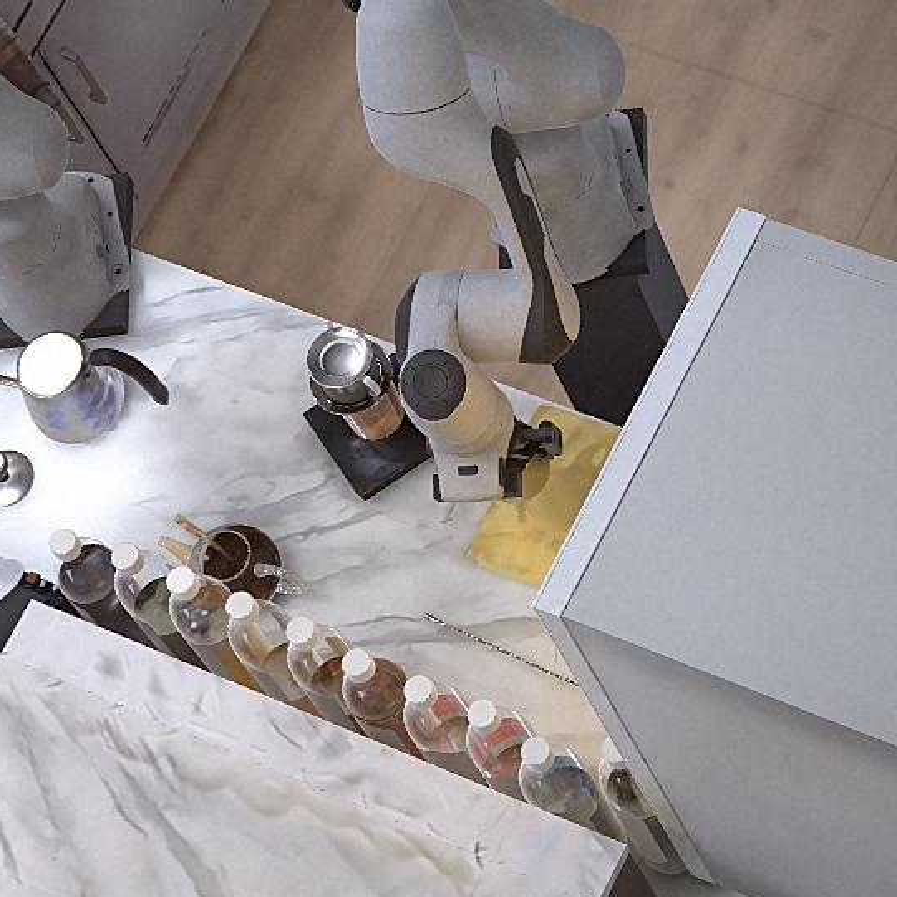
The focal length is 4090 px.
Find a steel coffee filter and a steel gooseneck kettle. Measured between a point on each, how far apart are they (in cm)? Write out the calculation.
Steel coffee filter: at (365, 387), depth ≈ 449.2 cm
Steel gooseneck kettle: at (78, 403), depth ≈ 466.4 cm
Offset across the image ≈ 32.8 cm
Depth offset = 466.4 - 449.2 = 17.2 cm
Total distance = √(offset across the image² + depth offset²) = √(32.8² + 17.2²) = 37.0 cm
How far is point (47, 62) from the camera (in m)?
5.409
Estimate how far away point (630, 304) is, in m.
4.668
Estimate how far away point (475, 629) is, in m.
4.495
